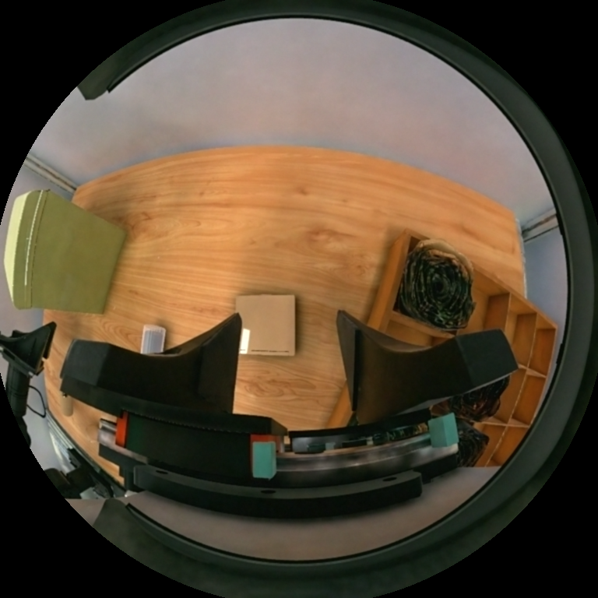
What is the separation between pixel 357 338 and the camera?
0.348 ft

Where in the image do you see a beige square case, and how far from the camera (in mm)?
(269,331), 226 mm

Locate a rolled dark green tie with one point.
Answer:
(438, 265)

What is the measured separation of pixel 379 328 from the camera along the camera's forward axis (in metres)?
0.182

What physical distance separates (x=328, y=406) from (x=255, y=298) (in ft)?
0.492

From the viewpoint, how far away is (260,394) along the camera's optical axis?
23.0 cm

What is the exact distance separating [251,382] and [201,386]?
0.542 ft

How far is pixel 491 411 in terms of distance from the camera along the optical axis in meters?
0.137

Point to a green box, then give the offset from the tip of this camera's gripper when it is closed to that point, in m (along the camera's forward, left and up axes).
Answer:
(77, 260), offset (0.038, 0.313, 0.063)

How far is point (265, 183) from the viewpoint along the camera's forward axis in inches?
10.23

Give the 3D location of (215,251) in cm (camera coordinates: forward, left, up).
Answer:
(25.3, 10.7, 6.1)

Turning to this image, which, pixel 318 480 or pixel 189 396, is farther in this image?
pixel 189 396

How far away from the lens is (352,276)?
0.238m

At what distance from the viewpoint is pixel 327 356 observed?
0.754ft

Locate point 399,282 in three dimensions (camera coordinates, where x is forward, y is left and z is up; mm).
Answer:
(185, -95, 16)

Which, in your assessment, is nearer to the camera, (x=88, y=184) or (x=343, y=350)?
(x=343, y=350)

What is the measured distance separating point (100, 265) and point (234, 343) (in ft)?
0.992

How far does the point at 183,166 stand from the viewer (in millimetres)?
278

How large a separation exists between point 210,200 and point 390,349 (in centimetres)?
29.6

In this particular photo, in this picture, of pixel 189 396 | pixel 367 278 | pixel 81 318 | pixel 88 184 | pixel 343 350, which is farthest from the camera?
pixel 88 184
